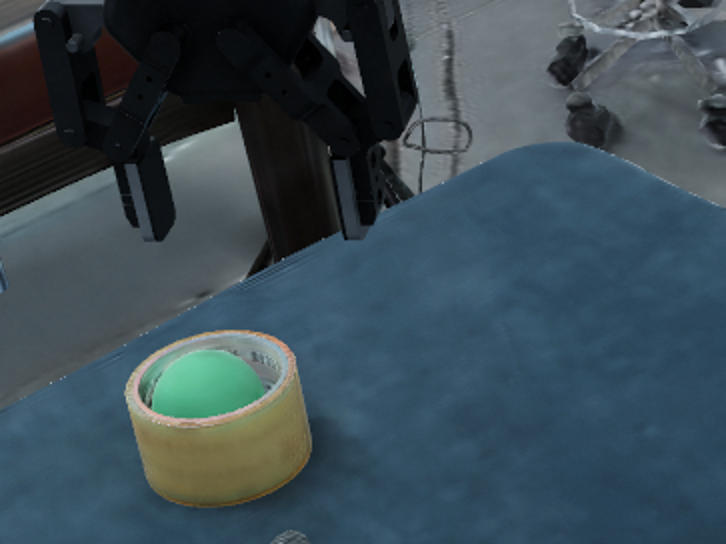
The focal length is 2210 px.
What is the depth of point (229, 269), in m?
2.874
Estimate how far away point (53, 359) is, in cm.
276.9
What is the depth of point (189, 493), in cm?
114.3
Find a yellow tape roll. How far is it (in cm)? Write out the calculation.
Location: (207, 453)
Edges: (136, 439), (303, 398)
Apparent span = sqrt((303 - 136)^2 + (439 - 398)^2) = 172 px
Physical span ≈ 8.9 cm
Depth = focal length * physical span / apparent span = 2210 * 8.9 / 172 = 114.4 cm
